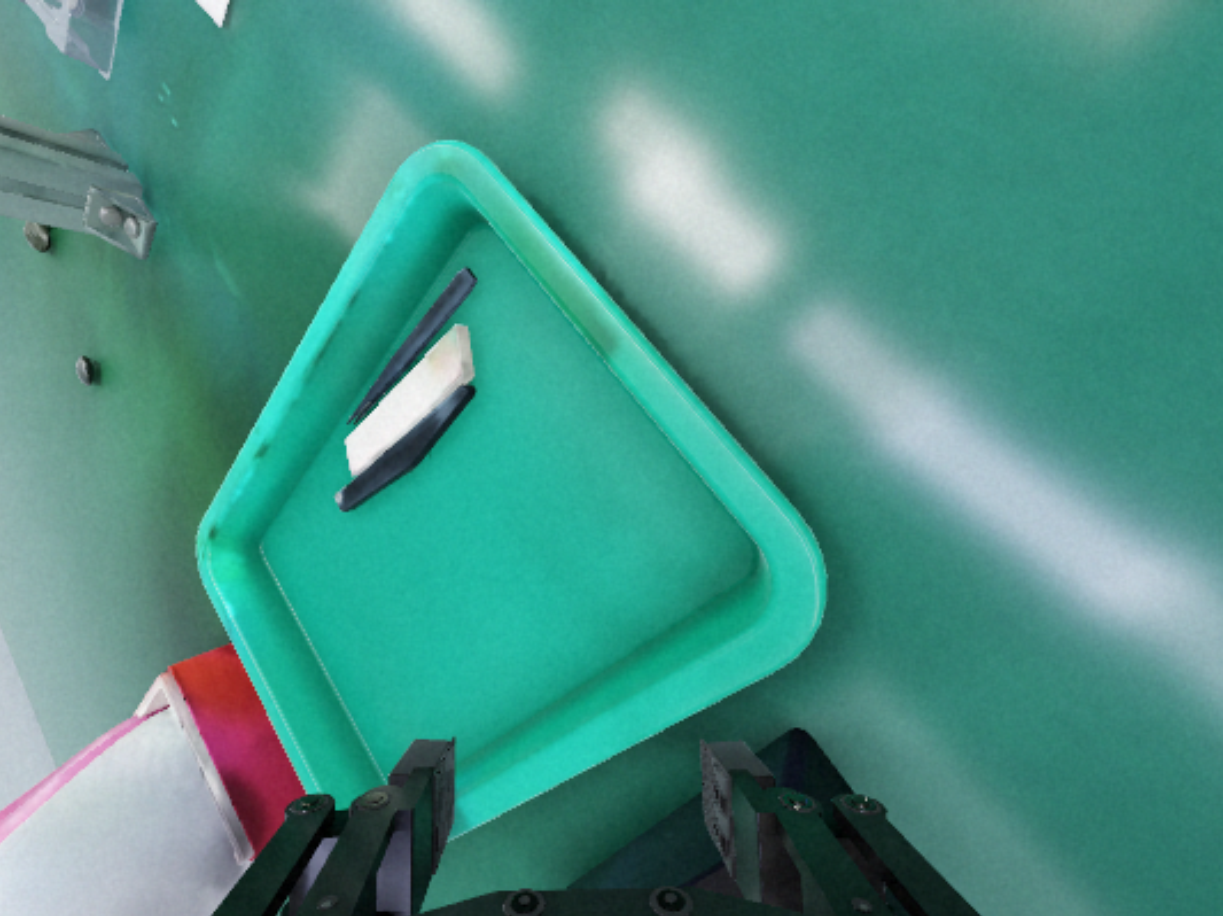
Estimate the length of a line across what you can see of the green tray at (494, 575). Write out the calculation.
True size ≈ 20.3 cm
Edge pixels: (293, 355), (633, 743)
Size in the image = √((633 − 293)² + (743 − 355)²) = 516 px
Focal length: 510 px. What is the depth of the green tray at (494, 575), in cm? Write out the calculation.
Distance = focal length × true size / size in the image = 510 × 20.3 / 516 = 20.1 cm
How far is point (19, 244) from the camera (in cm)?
45.8
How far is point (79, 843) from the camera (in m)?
0.237
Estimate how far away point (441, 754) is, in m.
0.102
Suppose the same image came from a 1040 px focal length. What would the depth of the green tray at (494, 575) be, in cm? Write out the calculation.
Distance = focal length × true size / size in the image = 1040 × 20.3 / 516 = 40.9 cm
